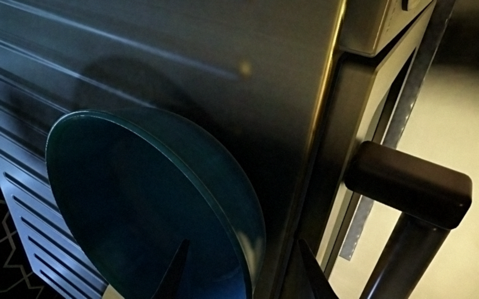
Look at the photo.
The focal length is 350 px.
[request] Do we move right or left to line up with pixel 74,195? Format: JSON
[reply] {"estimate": "left"}
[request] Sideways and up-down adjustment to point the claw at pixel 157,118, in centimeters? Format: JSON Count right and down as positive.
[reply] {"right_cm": -3.2, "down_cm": -5.0}
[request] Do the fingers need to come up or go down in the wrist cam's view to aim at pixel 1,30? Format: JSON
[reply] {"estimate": "up"}
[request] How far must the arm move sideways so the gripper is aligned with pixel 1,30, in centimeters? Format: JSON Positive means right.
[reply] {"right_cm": -14.7}
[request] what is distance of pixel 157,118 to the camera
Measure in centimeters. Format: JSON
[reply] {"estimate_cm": 12.9}
